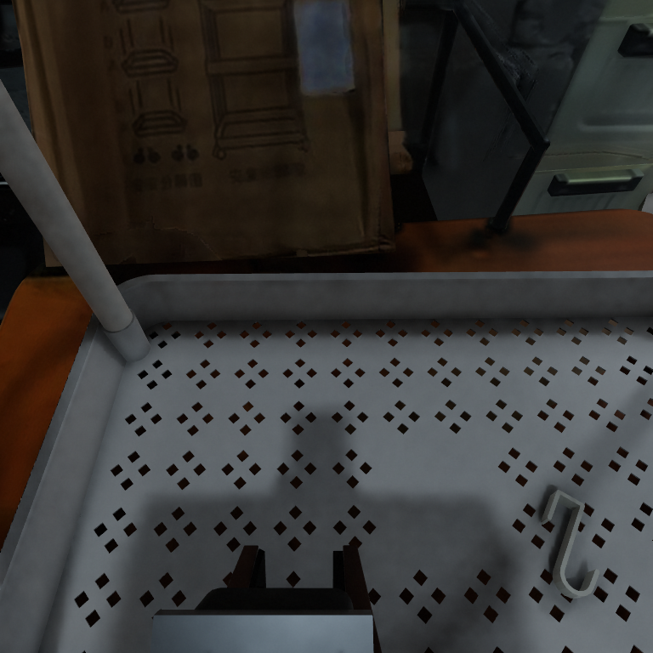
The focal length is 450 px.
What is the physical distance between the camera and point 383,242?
326 millimetres

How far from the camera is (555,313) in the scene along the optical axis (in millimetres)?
282

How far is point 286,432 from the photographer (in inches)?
9.41

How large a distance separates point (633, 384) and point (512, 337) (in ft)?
0.228

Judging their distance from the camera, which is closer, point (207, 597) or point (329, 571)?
point (207, 597)

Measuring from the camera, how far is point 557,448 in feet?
0.766

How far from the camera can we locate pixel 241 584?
0.390ft

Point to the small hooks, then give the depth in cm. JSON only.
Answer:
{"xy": [560, 566], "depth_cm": 19.1}

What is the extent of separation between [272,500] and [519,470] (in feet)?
0.408

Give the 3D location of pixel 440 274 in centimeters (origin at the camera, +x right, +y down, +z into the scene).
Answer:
(6.7, -3.1, 26.5)

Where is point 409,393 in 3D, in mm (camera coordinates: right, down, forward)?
(47, 38, 253)

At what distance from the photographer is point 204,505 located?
0.217 m

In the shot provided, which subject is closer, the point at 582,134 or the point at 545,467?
the point at 545,467

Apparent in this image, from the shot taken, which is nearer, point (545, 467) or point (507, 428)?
point (545, 467)

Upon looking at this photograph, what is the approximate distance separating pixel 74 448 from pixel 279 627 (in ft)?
0.648

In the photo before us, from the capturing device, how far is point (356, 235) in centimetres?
32.3

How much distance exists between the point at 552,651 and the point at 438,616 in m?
0.046

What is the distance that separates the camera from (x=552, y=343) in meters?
0.273
